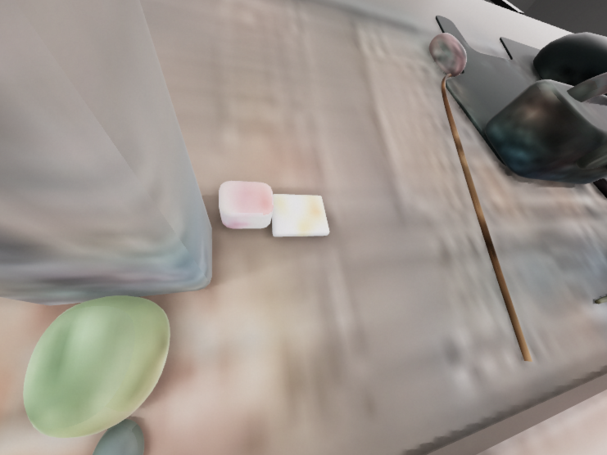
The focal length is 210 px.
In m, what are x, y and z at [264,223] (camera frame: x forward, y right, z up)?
(0.152, -0.030, 0.002)

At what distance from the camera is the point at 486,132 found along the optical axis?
305 mm

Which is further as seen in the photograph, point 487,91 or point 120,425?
point 487,91

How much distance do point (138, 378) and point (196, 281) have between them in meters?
0.04

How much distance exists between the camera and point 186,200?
0.08 m

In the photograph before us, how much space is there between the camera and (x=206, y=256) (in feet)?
0.39

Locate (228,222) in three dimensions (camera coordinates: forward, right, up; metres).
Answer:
(0.144, -0.053, 0.003)

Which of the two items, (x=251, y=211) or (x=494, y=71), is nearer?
(x=251, y=211)

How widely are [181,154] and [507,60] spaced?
2.462ft

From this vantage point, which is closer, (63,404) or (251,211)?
(63,404)

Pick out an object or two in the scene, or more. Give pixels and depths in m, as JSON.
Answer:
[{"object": "white slab", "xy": [293, 209], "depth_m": 0.166}, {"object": "pink white rounded cube", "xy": [255, 207], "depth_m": 0.140}]

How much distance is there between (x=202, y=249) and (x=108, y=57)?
0.279 ft

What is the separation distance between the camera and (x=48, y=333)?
3.18 inches

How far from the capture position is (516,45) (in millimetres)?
577

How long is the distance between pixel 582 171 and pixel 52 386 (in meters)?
0.50

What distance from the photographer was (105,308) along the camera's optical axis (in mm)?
90

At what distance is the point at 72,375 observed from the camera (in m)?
0.08

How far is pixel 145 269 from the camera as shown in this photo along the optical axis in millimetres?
81
